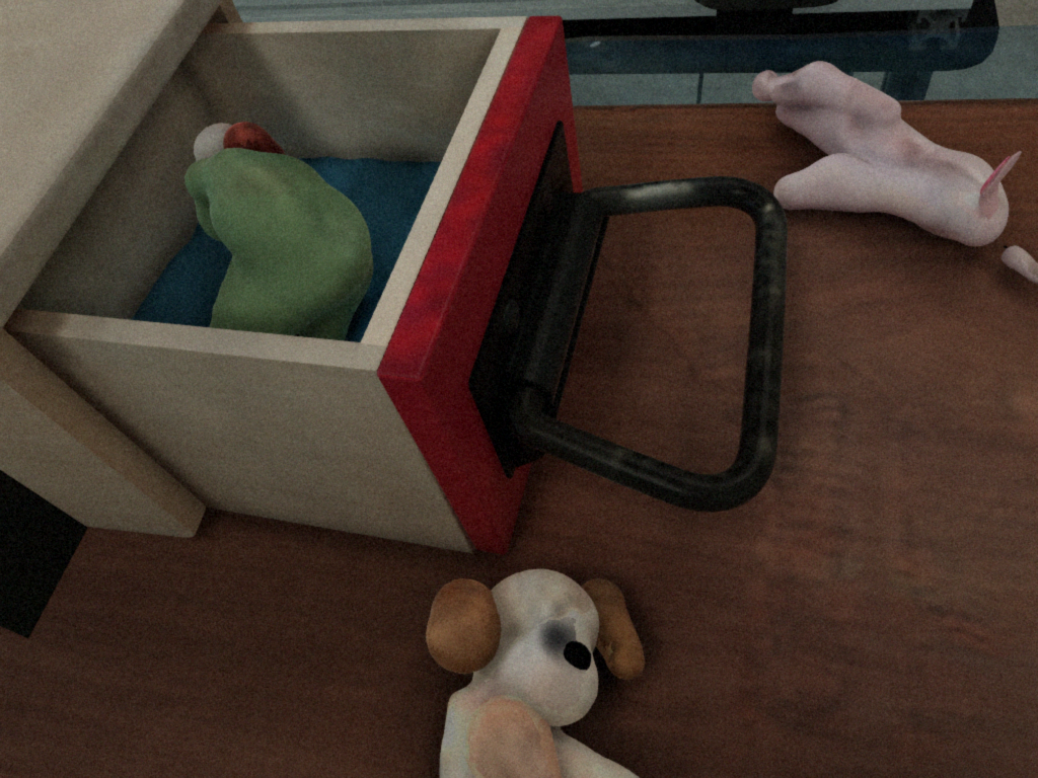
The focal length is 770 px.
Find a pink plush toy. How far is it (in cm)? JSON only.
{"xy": [974, 200], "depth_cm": 21.7}
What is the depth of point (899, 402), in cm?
21.0
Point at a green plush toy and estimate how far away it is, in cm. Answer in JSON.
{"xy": [286, 227], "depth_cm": 16.3}
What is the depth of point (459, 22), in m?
0.197
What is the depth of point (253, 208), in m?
0.159
